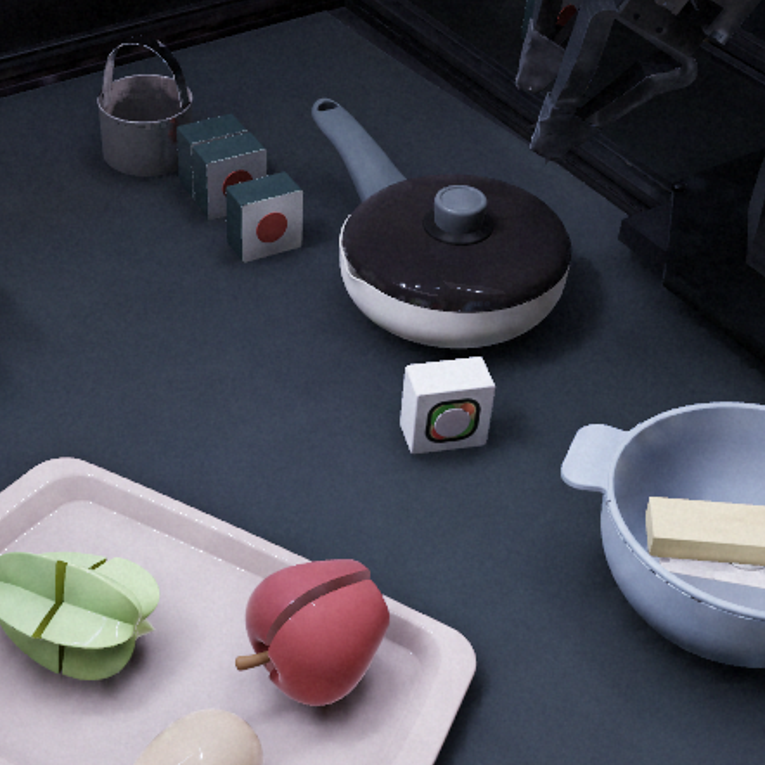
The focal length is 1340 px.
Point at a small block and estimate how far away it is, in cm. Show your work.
Pixel: (274, 222)
Endpoints: (226, 226), (302, 206)
Apparent size = sqrt((302 - 226)**2 + (226 - 206)**2) = 79 px
Actual size ~ 4.2 cm
Depth = focal length * actual size / apparent size = 1340 * 4.2 / 79 = 71.2 cm
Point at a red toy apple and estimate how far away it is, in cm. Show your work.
Pixel: (308, 632)
Endpoints: (280, 690), (345, 559)
Apparent size = sqrt((345 - 280)**2 + (690 - 559)**2) = 146 px
Actual size ~ 5.5 cm
Depth = focal length * actual size / apparent size = 1340 * 5.5 / 146 = 50.5 cm
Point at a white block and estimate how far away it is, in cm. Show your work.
Pixel: (452, 386)
Endpoints: (401, 410), (493, 400)
Apparent size = sqrt((493 - 401)**2 + (410 - 400)**2) = 93 px
Actual size ~ 4.2 cm
Depth = focal length * actual size / apparent size = 1340 * 4.2 / 93 = 60.5 cm
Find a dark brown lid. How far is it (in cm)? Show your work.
Pixel: (514, 250)
Endpoints: (342, 243), (570, 243)
Apparent size = 570 - 342 = 228 px
Actual size ~ 11.2 cm
Depth = focal length * actual size / apparent size = 1340 * 11.2 / 228 = 65.8 cm
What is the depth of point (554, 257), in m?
0.65
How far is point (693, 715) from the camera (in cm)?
51.6
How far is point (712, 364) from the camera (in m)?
0.66
